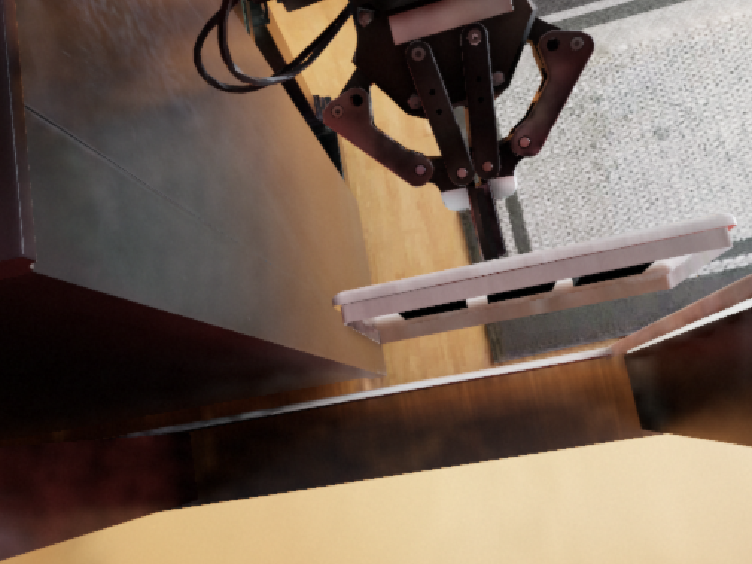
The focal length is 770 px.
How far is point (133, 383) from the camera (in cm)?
93.2
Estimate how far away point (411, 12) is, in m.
0.347
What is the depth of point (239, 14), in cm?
97.8
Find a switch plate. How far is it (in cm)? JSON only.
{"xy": [559, 268], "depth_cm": 32.7}
